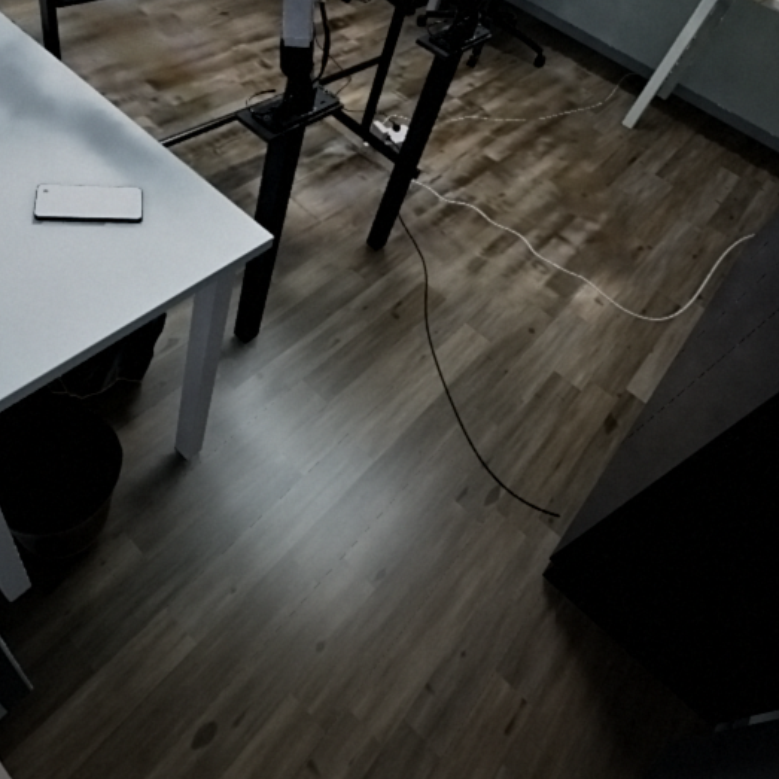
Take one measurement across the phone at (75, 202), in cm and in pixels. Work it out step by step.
Physical size ~ 16.1 cm
Edge pixels: (34, 202), (142, 204)
Size in the image = sqrt((142 - 34)**2 + (204 - 202)**2) = 108 px
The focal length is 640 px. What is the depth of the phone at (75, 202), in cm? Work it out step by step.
Distance = focal length * physical size / size in the image = 640 * 16.1 / 108 = 95.4 cm
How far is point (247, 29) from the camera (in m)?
3.03
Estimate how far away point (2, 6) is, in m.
2.72
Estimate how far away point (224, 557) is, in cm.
145.7
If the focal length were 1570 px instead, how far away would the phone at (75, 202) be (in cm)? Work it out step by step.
Distance = focal length * physical size / size in the image = 1570 * 16.1 / 108 = 234.0 cm
